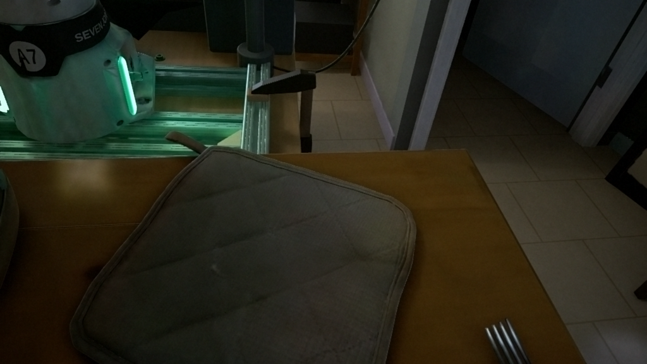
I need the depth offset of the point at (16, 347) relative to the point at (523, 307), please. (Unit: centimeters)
-5.2 centimetres
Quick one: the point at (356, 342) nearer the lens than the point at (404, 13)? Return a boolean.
true
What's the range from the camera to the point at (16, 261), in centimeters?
30.9 centimetres
